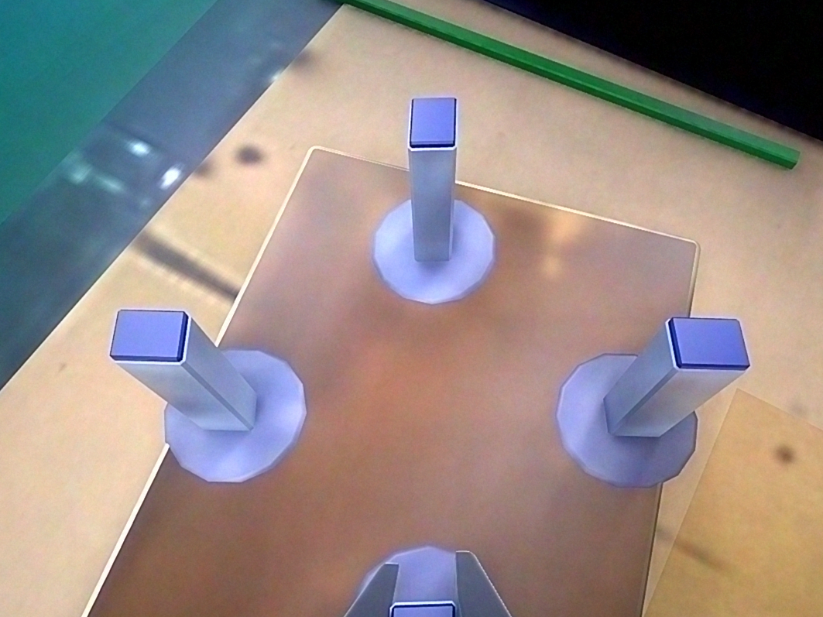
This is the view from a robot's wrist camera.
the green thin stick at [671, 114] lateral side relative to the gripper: right
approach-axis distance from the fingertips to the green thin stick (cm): 15.2
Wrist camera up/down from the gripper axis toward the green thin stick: up
